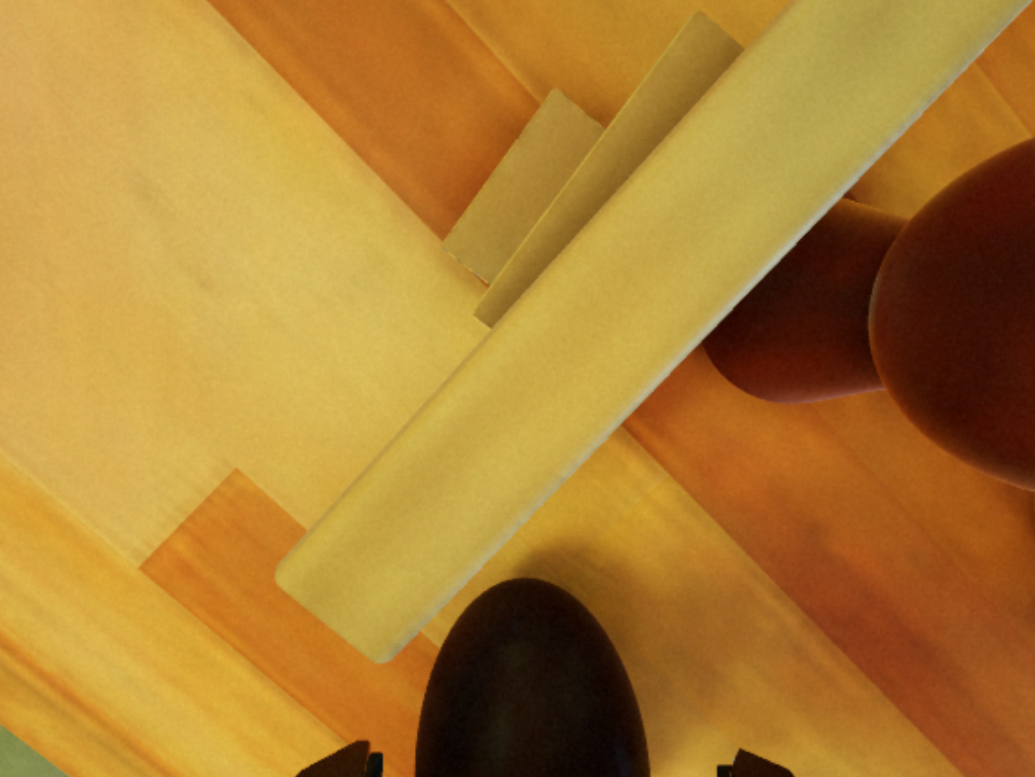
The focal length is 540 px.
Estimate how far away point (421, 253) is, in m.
0.10
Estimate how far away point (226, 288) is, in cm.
10.0
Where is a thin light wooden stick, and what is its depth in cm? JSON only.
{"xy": [801, 87], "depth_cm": 3.2}
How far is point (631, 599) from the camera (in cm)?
11.1
